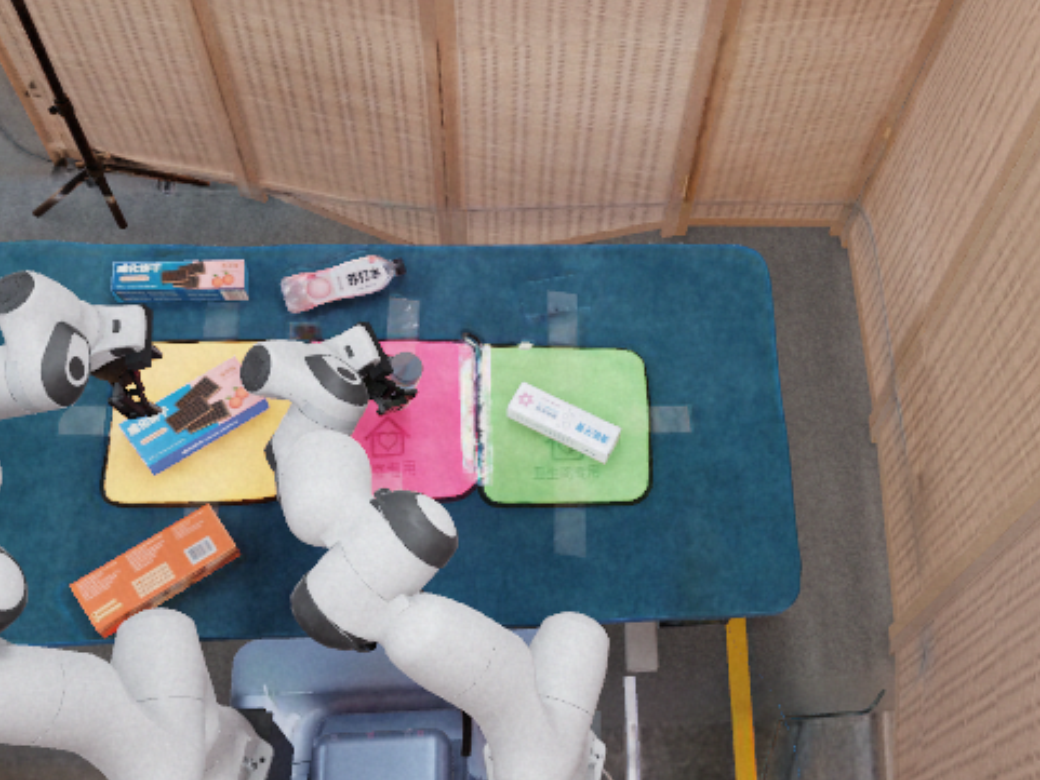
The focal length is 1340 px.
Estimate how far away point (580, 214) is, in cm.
317.2
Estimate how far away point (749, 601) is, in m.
2.240
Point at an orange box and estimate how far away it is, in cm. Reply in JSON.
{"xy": [126, 593], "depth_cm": 206.0}
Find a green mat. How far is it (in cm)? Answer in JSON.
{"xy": [615, 381], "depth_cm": 237.6}
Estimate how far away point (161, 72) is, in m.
2.854
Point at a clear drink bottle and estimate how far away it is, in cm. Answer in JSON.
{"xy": [323, 281], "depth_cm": 231.7}
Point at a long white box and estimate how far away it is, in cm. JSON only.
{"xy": [600, 437], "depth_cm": 228.2}
